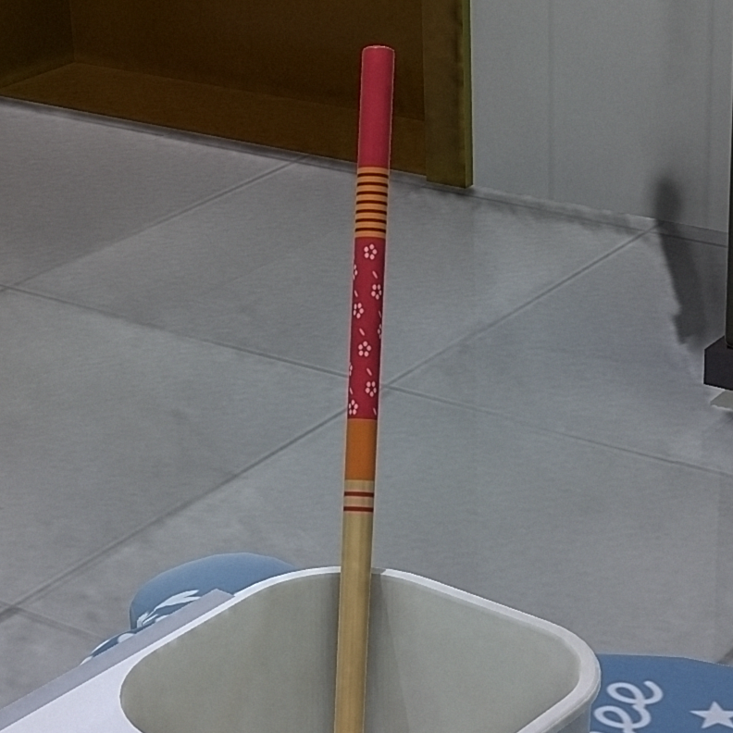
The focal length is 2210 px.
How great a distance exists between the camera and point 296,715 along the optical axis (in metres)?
0.427

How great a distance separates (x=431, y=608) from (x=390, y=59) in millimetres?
105

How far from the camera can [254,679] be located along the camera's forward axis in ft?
1.372

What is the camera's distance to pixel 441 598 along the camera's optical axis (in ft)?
1.349

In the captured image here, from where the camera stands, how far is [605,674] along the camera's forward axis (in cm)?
61.2

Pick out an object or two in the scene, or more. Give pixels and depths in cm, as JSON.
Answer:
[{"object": "red ended chopstick", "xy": [369, 152], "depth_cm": 42.1}]

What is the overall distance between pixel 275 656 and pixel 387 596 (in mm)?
24

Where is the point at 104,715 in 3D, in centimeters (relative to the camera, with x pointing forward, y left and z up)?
(37.4, 4.5, -5.9)

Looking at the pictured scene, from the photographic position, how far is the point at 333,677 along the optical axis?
42.7 centimetres

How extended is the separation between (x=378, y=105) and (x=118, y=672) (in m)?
0.118

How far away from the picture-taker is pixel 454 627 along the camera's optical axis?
411mm

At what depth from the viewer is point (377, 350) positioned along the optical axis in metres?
0.418

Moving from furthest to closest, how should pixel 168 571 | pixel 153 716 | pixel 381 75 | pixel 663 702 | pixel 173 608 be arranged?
pixel 168 571, pixel 173 608, pixel 663 702, pixel 381 75, pixel 153 716

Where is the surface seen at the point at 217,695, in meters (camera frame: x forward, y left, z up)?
(0.410, 0.028, -0.061)

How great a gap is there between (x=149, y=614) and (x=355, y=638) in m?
0.264

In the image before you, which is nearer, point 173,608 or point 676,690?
point 676,690

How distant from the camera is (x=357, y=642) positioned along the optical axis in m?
0.412

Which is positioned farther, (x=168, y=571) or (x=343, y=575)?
(x=168, y=571)
